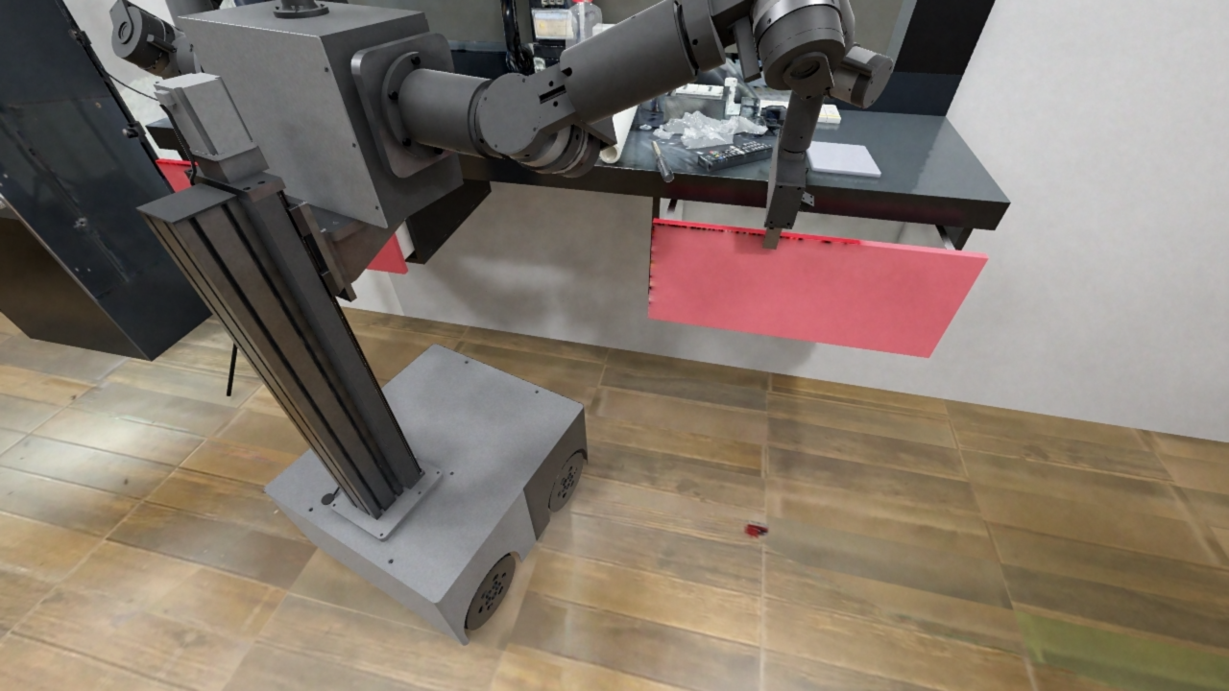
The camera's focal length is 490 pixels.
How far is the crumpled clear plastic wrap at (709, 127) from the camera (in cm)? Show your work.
Real size ≈ 20.1 cm
Opposite edges: (656, 135), (752, 121)
Size in the image = √((752 − 656)² + (135 − 121)²) = 97 px
Distance = focal length × real size / size in the image = 490 × 20.1 / 97 = 101.5 cm
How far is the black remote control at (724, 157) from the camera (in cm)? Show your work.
Real size ≈ 15.7 cm
Opposite edges: (698, 164), (771, 147)
Size in the image = √((771 − 698)² + (164 − 147)²) = 75 px
Distance = focal length × real size / size in the image = 490 × 15.7 / 75 = 102.6 cm
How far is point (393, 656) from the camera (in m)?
1.17
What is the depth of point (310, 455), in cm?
121.6
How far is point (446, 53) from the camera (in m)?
0.68
